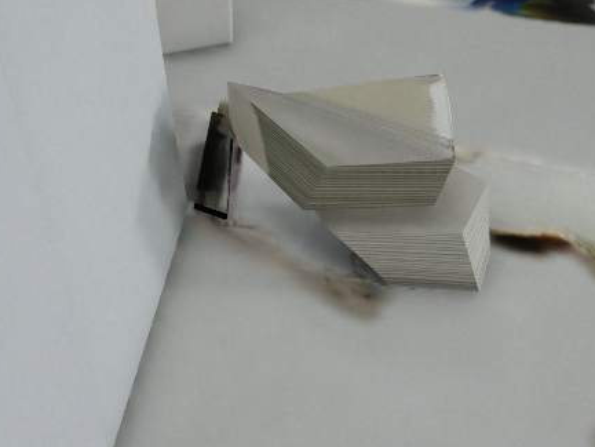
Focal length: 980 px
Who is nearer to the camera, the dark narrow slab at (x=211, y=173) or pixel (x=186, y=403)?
pixel (x=186, y=403)
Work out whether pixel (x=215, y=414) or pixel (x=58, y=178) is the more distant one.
pixel (x=215, y=414)
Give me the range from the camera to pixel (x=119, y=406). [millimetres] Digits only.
389
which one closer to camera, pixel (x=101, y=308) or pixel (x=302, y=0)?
pixel (x=101, y=308)
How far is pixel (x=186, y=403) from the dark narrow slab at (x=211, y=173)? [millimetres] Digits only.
149
